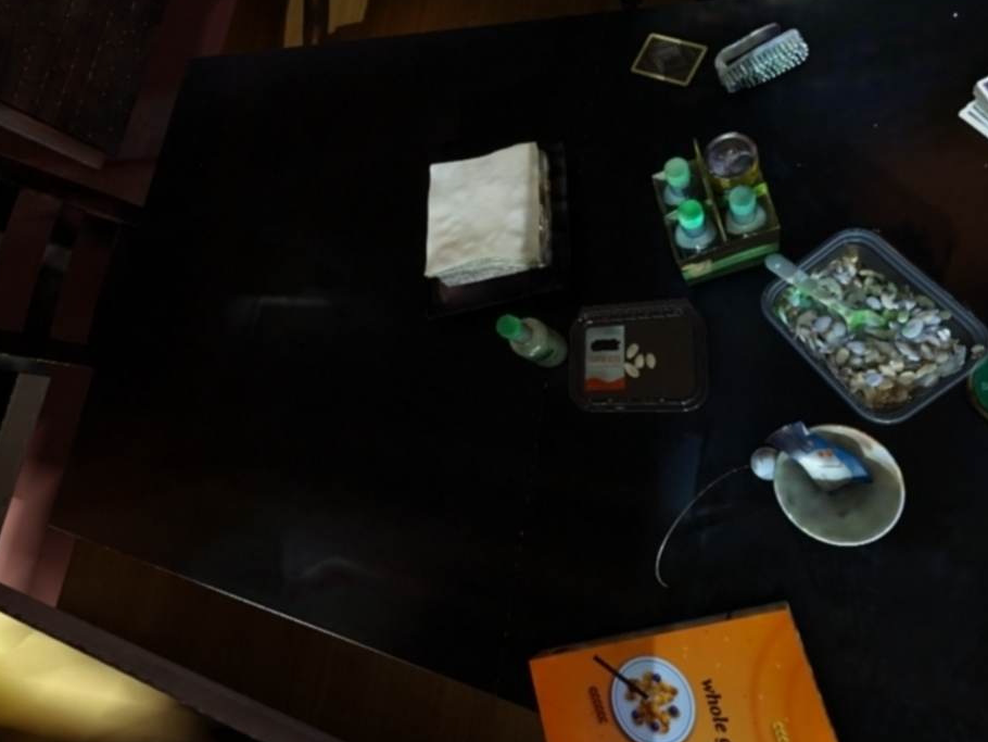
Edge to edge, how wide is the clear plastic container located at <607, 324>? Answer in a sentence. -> From the image, the width of the clear plastic container located at <607, 324> is estimated at 17.4 cm.
